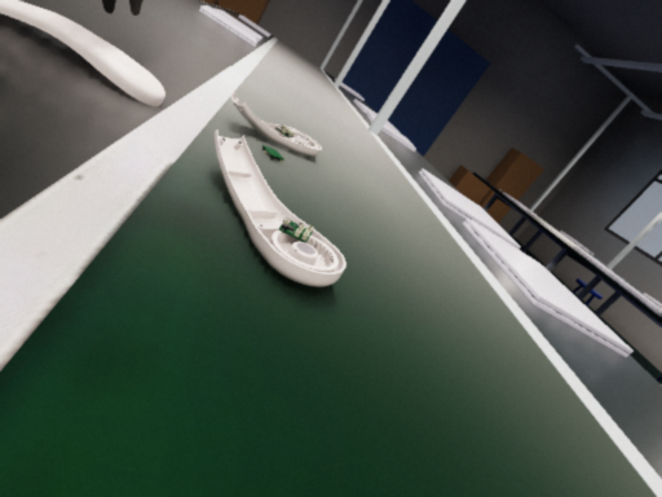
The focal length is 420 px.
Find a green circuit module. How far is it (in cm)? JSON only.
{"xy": [298, 231], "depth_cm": 30.8}
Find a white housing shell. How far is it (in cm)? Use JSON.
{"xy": [69, 33], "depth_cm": 38.4}
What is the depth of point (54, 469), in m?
0.123
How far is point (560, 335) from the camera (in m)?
0.615
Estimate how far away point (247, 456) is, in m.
0.162
